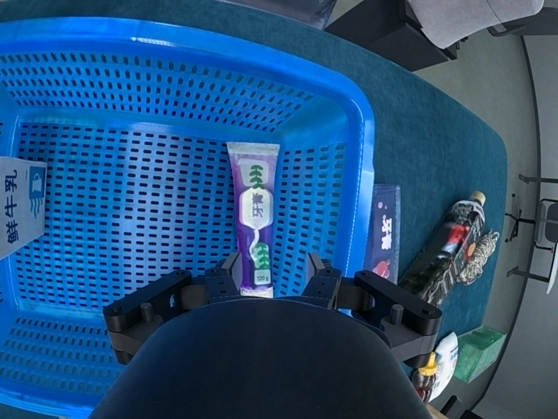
> depth of the dark bottle seen at (466, 233) relative to the purple toothpaste tube seen at (257, 260), how much more
In inches, please.
Approx. 4.4 inches.
> Report the point-to-point distance between the blue basket seen at (320, 124) and the dark bottle seen at (466, 233). In inches, please.
Approx. 12.4 inches.
> What's the z-distance of the blue basket seen at (320, 124) from the camera, in inches?
Approx. 8.3 inches.
> What distance is there between the spot at pixel (278, 352) and the spot at pixel (169, 174), in inches?
Approx. 8.6 inches.
> How much extra depth does the spot at pixel (174, 65) have over the spot at pixel (133, 25), in inches?
Approx. 1.3 inches.
> what is distance of the spot at pixel (458, 269) to the camera
In inches, please.
Approx. 13.6 inches.
> Which object lies further away from the lens, the spot at pixel (169, 174) or the spot at pixel (278, 352)?
The spot at pixel (169, 174).
